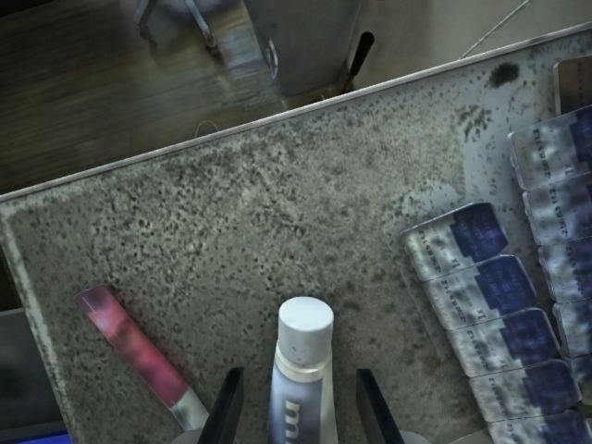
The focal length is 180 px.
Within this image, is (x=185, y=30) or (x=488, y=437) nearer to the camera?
(x=488, y=437)

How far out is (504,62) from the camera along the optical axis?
0.104 metres

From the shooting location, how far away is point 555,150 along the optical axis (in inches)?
3.43

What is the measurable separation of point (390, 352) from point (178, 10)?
5.248 feet

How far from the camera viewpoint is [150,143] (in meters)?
0.988

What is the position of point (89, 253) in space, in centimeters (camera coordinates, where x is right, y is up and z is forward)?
(-12.7, -2.0, 11.2)

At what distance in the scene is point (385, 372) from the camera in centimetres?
11.4

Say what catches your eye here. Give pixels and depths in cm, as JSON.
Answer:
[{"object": "lip gloss", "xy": [104, 309], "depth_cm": 10.2}, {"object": "long white cord", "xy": [516, 12], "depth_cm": 21.4}, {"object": "plunger", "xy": [362, 54], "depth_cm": 55.0}, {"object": "blue white pack", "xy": [446, 258], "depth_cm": 9.6}, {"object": "office chair", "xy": [142, 17], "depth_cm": 87.0}, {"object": "toothpaste tube", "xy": [294, 416], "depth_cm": 8.9}]

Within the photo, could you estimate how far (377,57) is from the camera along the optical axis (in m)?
0.593

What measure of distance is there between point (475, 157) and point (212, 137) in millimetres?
155

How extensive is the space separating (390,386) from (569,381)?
8.5 centimetres

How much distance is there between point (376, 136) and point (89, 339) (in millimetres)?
216

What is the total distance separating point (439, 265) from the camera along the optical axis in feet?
0.317

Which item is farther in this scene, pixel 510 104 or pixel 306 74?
pixel 306 74

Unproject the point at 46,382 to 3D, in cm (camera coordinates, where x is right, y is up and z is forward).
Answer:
(-32.4, -20.9, 23.7)

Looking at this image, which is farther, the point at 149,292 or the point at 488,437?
the point at 488,437

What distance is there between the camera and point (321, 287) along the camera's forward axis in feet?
0.366

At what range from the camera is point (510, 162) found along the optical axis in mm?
107
